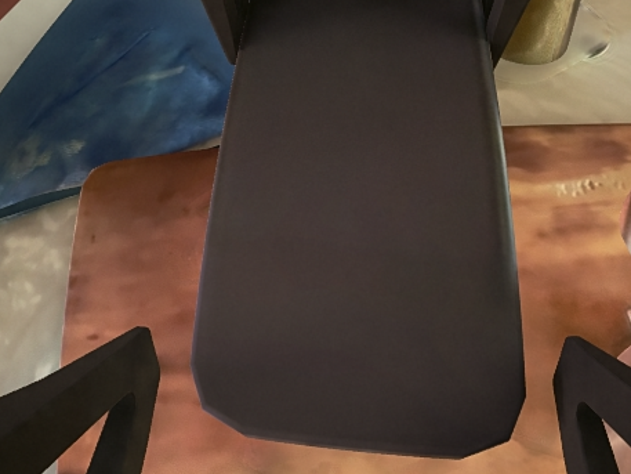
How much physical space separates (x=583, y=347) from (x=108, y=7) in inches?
16.28

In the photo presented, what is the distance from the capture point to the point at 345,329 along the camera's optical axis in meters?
0.12

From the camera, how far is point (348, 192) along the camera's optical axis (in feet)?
0.44

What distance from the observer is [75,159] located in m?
0.31

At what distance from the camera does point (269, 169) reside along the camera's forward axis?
0.14 meters

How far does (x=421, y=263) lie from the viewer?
12.3 centimetres

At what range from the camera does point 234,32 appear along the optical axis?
157 mm

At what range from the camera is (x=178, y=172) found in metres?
0.29

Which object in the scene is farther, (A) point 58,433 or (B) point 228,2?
(B) point 228,2

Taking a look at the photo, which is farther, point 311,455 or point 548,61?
point 548,61

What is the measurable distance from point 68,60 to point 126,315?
8.70 inches

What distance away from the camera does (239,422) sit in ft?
0.38

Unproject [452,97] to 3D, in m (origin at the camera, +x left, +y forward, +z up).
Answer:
(-0.037, 0.142, 0.038)

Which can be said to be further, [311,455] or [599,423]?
[311,455]

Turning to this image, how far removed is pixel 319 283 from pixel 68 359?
174 mm

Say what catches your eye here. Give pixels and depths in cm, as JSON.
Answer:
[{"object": "black phone", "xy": [416, 325], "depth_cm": 11.8}]

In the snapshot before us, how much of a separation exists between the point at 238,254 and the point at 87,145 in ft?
0.76

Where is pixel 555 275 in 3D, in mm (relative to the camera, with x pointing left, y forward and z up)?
(-116, 246, -19)
